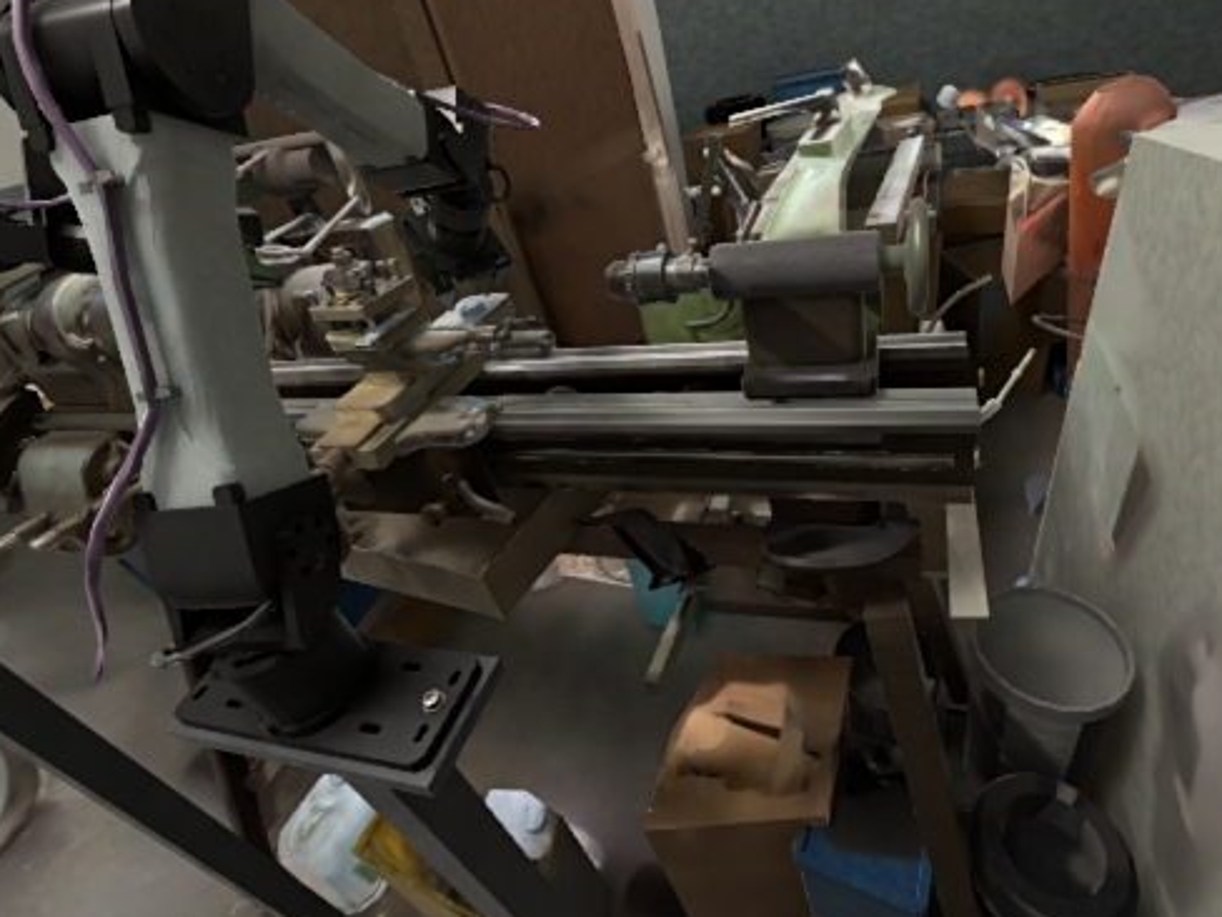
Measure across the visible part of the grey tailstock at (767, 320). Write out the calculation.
Physical size ≈ 14.7 cm
Opposite edges: (766, 240), (768, 400)
Apparent size = √((768 - 766)² + (400 - 240)²) = 160 px
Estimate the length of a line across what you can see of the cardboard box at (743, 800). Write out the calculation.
Physical size ≈ 24.5 cm
Opposite edges: (656, 786), (828, 814)
Apparent size = √((828 - 656)² + (814 - 786)²) = 174 px
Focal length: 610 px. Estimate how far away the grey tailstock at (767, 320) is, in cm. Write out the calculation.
Distance from the camera = focal length × physical size / apparent size = 610 × 14.7 / 160 = 56.0 cm
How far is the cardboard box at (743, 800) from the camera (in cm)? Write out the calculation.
Distance from the camera = focal length × physical size / apparent size = 610 × 24.5 / 174 = 85.9 cm
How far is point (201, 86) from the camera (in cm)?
30.3
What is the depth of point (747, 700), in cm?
97.0
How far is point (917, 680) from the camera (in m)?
0.641
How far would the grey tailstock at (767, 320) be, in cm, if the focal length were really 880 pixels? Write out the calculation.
Distance from the camera = focal length × physical size / apparent size = 880 × 14.7 / 160 = 80.8 cm
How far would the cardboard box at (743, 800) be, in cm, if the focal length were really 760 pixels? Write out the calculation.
Distance from the camera = focal length × physical size / apparent size = 760 × 24.5 / 174 = 107.0 cm
